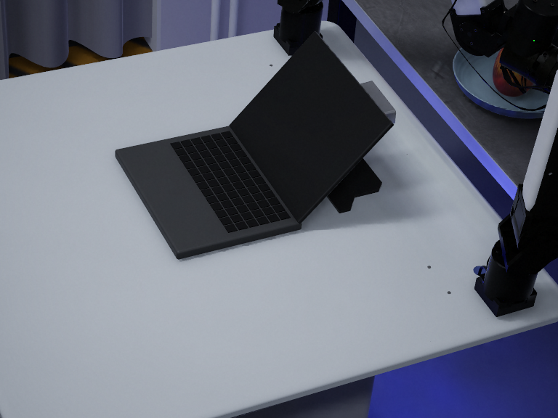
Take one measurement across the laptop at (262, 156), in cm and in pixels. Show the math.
Actual size ≈ 32.0 cm
Edge pixels: (154, 222), (368, 94)
Size in the image = √((368 − 154)² + (222 − 94)²) = 249 px
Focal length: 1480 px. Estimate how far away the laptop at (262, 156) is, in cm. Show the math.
Depth = focal length × actual size / size in the image = 1480 × 32.0 / 249 = 190.2 cm
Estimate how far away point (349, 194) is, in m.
1.97
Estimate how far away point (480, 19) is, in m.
1.97
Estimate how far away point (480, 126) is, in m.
2.11
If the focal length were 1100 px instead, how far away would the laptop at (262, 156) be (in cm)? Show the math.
Depth = focal length × actual size / size in the image = 1100 × 32.0 / 249 = 141.4 cm
